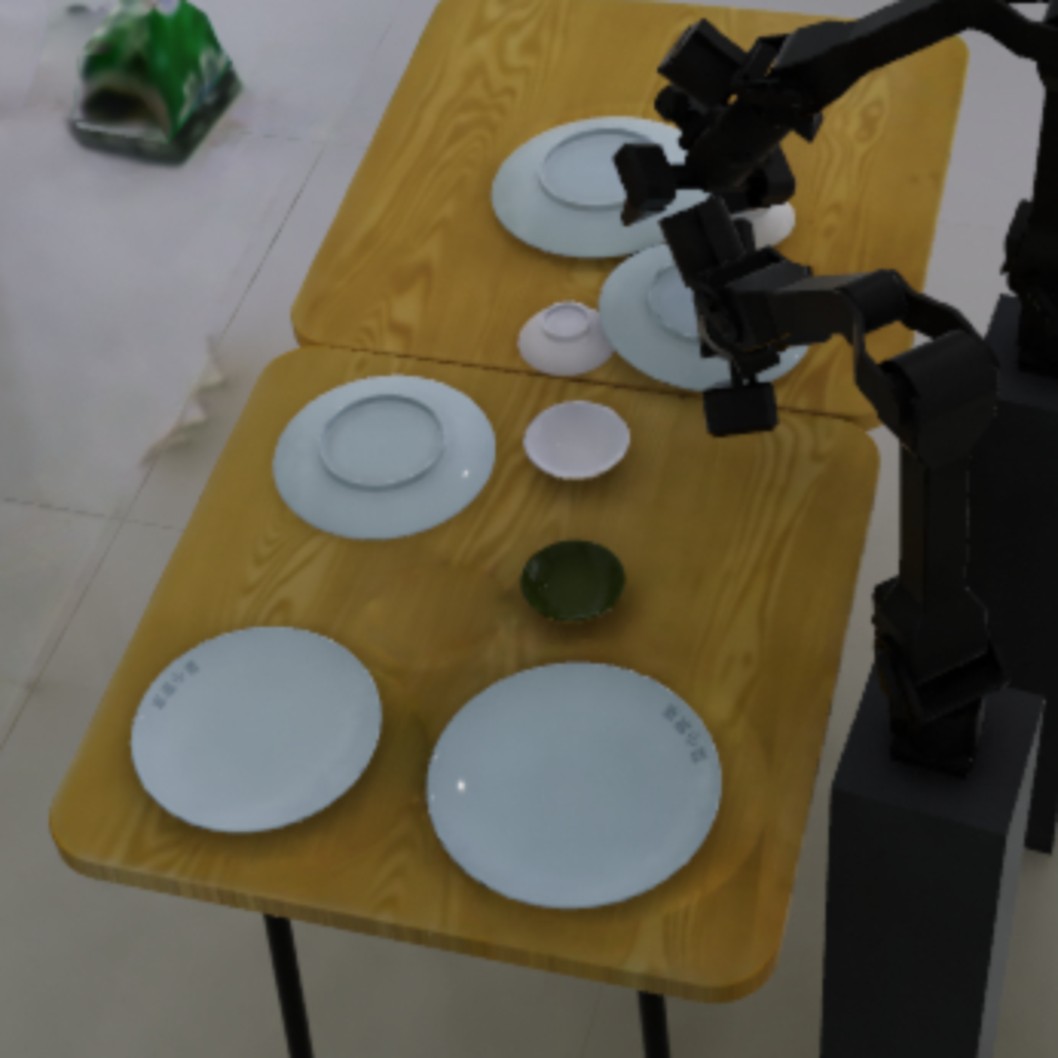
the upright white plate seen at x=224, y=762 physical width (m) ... 0.21
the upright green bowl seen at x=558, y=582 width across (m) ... 0.09
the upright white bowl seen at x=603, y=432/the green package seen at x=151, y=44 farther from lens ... green package
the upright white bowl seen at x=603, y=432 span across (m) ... 0.10
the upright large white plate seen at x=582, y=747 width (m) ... 0.23
